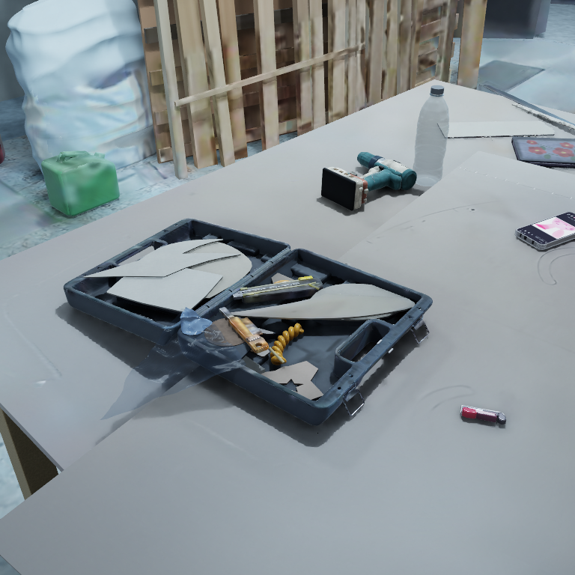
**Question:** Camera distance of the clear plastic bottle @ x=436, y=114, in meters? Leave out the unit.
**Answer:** 1.50

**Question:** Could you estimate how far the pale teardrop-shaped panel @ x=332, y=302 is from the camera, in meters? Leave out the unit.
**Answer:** 1.10

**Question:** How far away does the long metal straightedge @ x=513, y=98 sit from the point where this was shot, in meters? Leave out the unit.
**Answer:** 2.12

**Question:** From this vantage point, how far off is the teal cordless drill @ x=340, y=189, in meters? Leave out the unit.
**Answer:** 1.50

